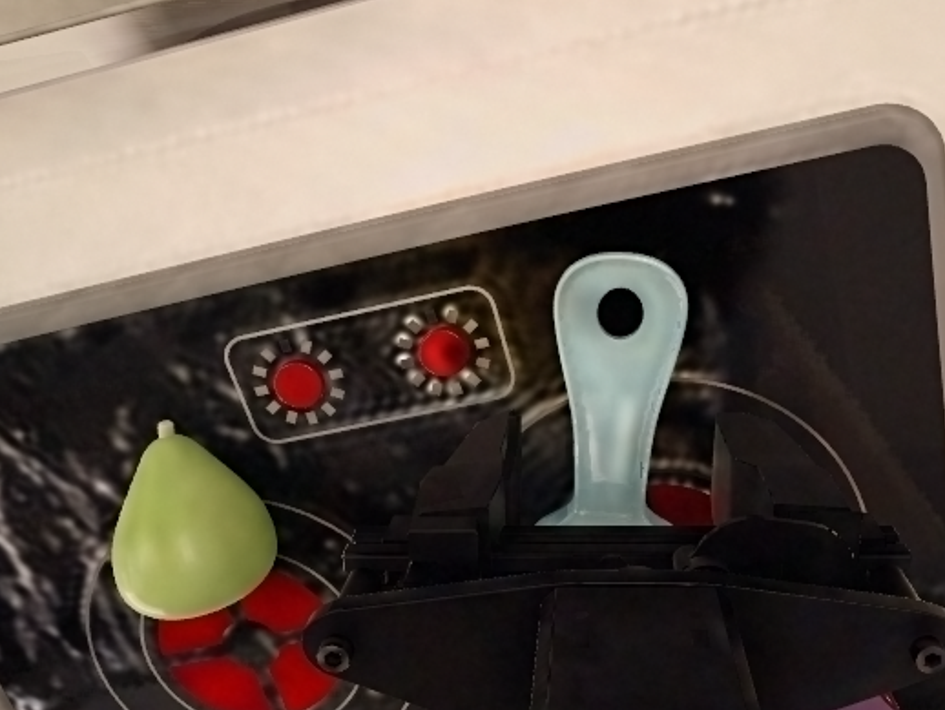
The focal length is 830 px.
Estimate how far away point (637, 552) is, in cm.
14.3
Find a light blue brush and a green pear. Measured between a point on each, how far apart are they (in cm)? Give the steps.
Light blue brush: at (612, 389), depth ≈ 19.8 cm
Green pear: at (208, 517), depth ≈ 18.5 cm
Offset across the image ≈ 9.4 cm
Depth offset = 19.8 − 18.5 = 1.3 cm
Distance = √(offset across the image² + depth offset²) = √(9.4² + 1.3²) = 9.5 cm
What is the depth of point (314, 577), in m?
0.220
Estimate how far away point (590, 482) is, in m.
0.197
